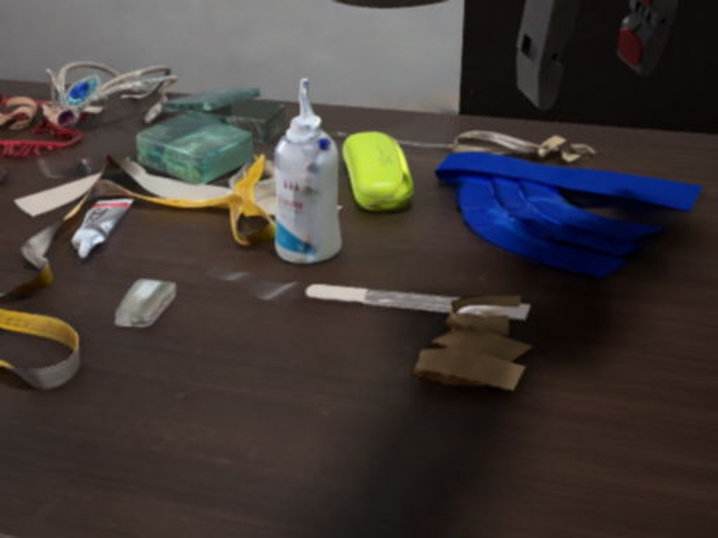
Can you tell me whether the yellow tape measure at <37, 244> or the translucent green box at <190, 159> is closer to the camera?
a. the yellow tape measure b. the translucent green box
Answer: a
Say the depth of the point at <91, 509>.
a. 0.296 m b. 0.608 m
Answer: b
The glue bottle at <316, 203> to the small clear box at <136, 310>, how far?
a. 0.189 m b. 0.129 m
Answer: a
What distance is the small clear box at <136, 310> from the camera at?
a. 0.372 m b. 0.793 m
Answer: b
How distant is the tan strip at <487, 349> from the translucent green box at <190, 159>?
a. 0.286 m b. 0.450 m
Answer: b
How far away from the viewer does the tan strip at <487, 349> sit?
a. 1.274 m b. 0.751 m
Answer: b
Depth to the point at <370, 485>, please.
a. 0.626 m b. 1.279 m c. 0.306 m d. 2.615 m
Answer: a
Which of these two is further from the camera: the point at <563, 509>, the glue bottle at <316, 203>?
a. the point at <563, 509> b. the glue bottle at <316, 203>
Answer: b
